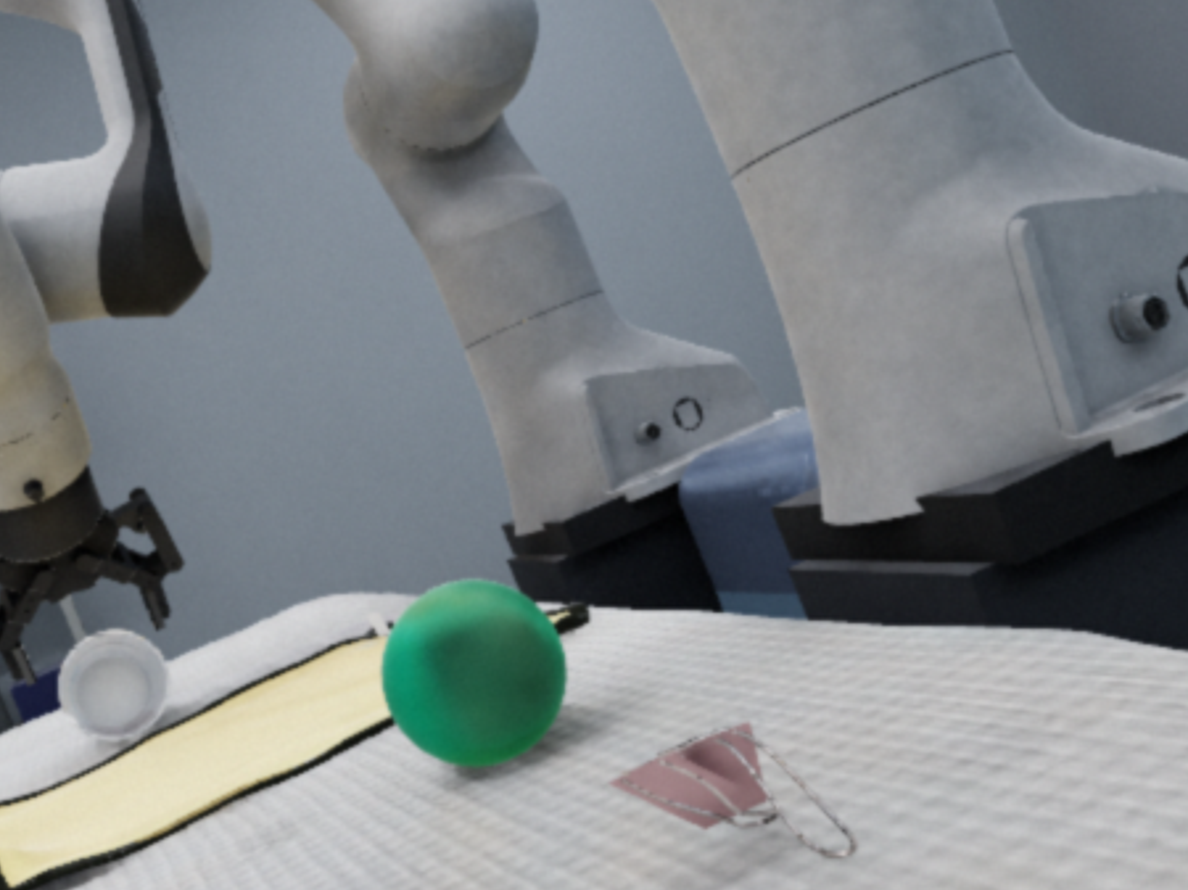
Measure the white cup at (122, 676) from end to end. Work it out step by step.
True span ~ 7.3 cm
Edge pixels: (74, 725), (152, 647)
Span in the image = sqrt((152 - 74)**2 + (725 - 647)**2) = 110 px
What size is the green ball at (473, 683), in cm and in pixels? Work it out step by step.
True span ~ 6.1 cm
Edge pixels: (473, 578), (473, 765)
Span in the image = 765 - 578 = 187 px
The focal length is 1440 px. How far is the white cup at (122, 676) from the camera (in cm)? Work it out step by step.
Distance from the camera = focal length * true span / span in the image = 1440 * 7.3 / 110 = 95.6 cm
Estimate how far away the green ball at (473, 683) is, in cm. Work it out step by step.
Distance from the camera = focal length * true span / span in the image = 1440 * 6.1 / 187 = 47.0 cm
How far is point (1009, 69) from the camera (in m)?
0.513
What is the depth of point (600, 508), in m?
0.962
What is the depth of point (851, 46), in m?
0.501
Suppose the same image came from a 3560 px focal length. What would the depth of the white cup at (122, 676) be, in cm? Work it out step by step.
Distance from the camera = focal length * true span / span in the image = 3560 * 7.3 / 110 = 236.3 cm
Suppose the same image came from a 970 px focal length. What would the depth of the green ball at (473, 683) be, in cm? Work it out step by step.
Distance from the camera = focal length * true span / span in the image = 970 * 6.1 / 187 = 31.6 cm
